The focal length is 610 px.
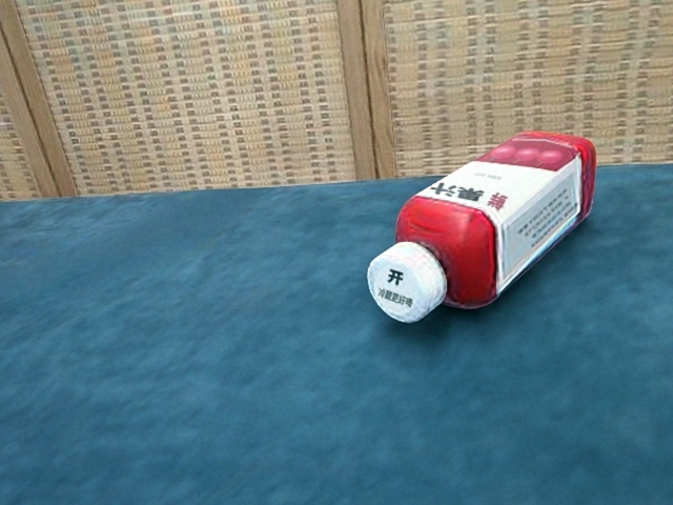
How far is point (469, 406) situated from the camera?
279mm

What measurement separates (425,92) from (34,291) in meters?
0.58

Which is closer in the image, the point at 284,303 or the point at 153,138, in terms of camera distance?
the point at 284,303

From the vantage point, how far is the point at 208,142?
929 mm

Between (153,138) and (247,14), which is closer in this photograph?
(247,14)

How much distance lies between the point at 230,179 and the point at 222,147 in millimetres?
52

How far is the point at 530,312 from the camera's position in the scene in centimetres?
33.9

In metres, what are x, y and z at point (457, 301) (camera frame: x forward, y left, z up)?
(0.332, -0.067, -0.027)

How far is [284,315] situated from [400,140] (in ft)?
1.83

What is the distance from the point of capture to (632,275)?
361mm

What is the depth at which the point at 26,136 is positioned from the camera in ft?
3.19

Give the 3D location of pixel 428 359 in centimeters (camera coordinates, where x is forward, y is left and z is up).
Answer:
(31.3, -4.8, -5.5)

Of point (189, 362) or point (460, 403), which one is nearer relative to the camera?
point (460, 403)

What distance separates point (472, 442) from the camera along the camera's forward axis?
26.0cm

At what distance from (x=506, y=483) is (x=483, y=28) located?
668 mm

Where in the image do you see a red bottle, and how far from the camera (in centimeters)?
(533, 197), 34.7 centimeters

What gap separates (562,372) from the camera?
292mm

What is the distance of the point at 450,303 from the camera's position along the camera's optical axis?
33.6 cm
